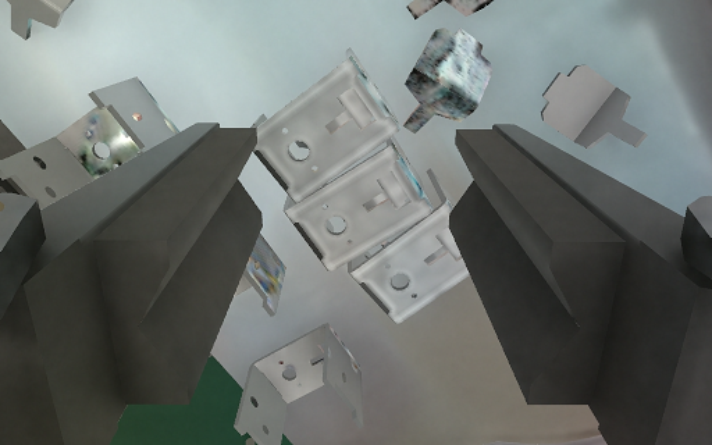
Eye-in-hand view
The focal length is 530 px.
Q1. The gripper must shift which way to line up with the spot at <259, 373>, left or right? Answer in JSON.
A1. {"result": "left"}

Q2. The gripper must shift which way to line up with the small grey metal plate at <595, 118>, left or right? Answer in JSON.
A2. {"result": "right"}

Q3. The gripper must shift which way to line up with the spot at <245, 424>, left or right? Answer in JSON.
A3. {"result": "left"}

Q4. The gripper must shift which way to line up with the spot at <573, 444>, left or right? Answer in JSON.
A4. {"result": "right"}

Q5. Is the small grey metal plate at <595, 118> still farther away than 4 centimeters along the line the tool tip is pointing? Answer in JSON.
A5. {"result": true}

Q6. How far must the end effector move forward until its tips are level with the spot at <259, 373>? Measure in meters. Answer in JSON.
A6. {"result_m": 0.052}

